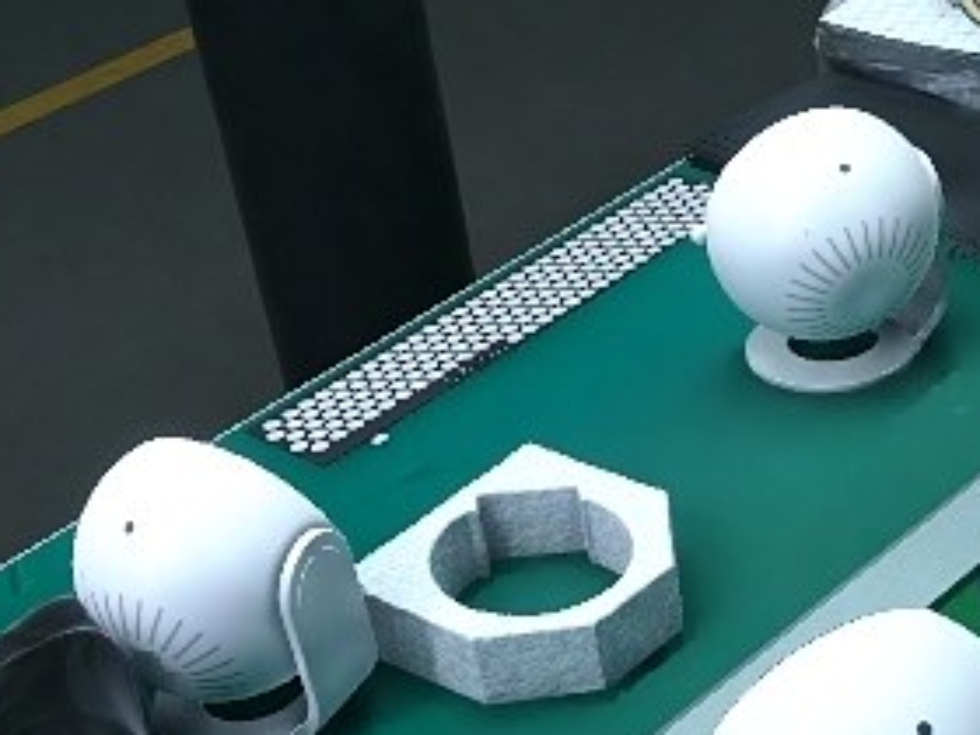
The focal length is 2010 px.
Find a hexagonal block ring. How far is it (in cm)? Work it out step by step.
Location: (551, 491)
Edge pixels: (413, 674), (668, 494)
Size in the image = √((668 - 413)² + (674 - 494)²) = 312 px
Physical size ≈ 13.4 cm
Depth = focal length · physical size / size in the image = 2010 · 13.4 / 312 = 86.3 cm
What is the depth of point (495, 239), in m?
2.85
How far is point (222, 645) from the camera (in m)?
0.77
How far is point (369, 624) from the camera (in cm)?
82.0
